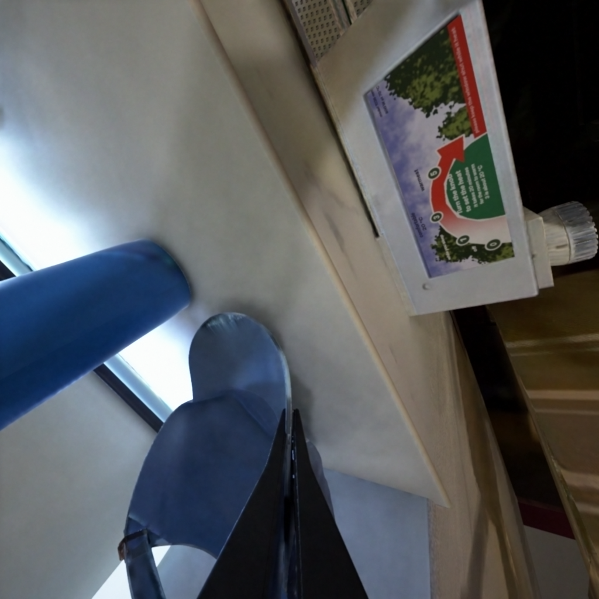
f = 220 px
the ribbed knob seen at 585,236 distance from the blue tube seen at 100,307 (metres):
0.40
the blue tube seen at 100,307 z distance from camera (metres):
0.14
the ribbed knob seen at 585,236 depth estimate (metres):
0.20
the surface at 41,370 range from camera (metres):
0.12
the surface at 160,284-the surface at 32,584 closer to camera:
surface at 160,284
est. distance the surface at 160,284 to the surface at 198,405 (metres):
0.17
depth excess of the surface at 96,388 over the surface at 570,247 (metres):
0.10
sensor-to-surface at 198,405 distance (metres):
0.27
